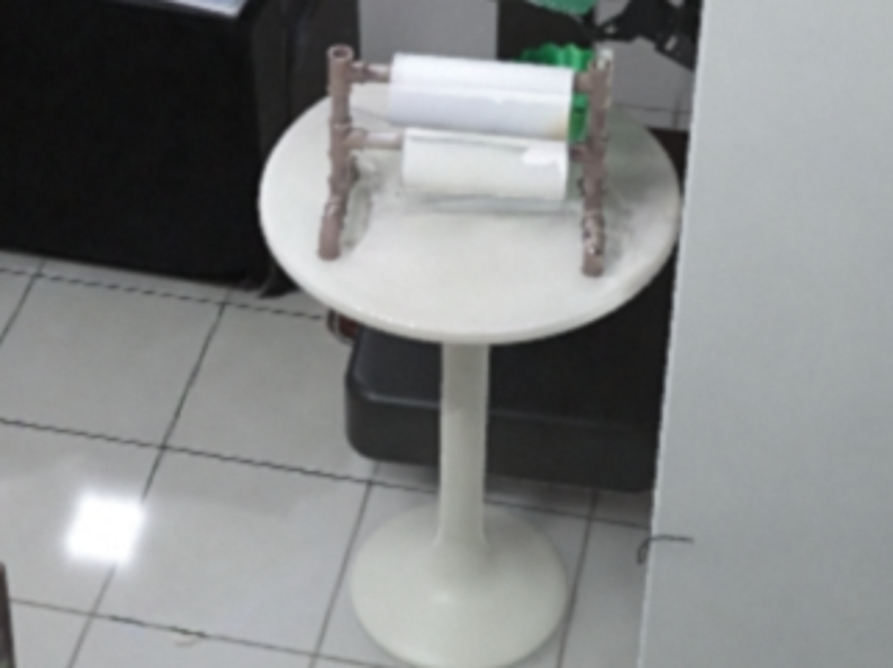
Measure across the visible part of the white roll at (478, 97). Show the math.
True size ≈ 24.1 cm
Edge pixels: (388, 90), (570, 105)
Size in pixels = sqrt((570 - 388)^2 + (105 - 90)^2) = 183 px
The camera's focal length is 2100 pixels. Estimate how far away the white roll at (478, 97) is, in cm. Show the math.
Depth = focal length * true size / size in pixels = 2100 * 24.1 / 183 = 276.6 cm
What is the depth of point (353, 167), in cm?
299.7
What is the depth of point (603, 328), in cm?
373.4
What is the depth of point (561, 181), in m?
2.853
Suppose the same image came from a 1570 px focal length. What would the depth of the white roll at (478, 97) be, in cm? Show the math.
Depth = focal length * true size / size in pixels = 1570 * 24.1 / 183 = 206.8 cm
